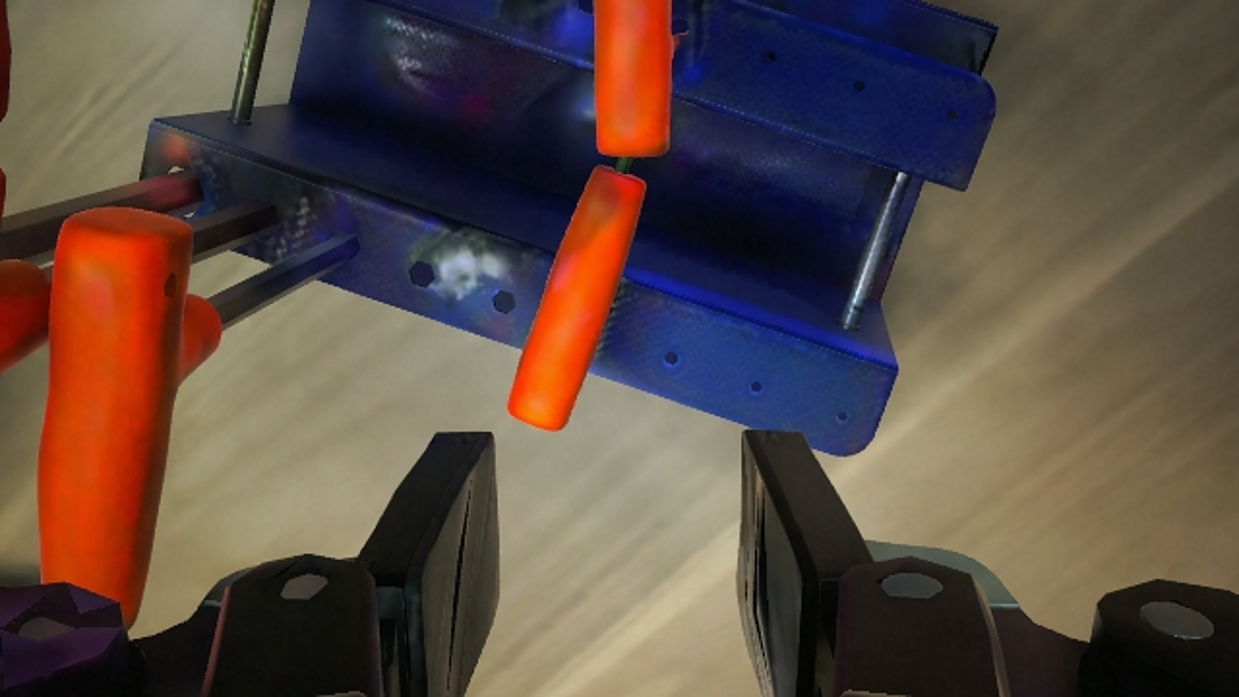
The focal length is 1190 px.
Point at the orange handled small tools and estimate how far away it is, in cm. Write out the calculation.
Position in the image: (628, 45)
Endpoints: (594, 78), (671, 78)
Span in the image = 671 - 594 = 77 px
Physical span ~ 1.4 cm
Distance from the camera = focal length * physical span / span in the image = 1190 * 1.4 / 77 = 21.6 cm
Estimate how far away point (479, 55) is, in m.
0.35
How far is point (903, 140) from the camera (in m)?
0.27
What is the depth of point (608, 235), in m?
0.24
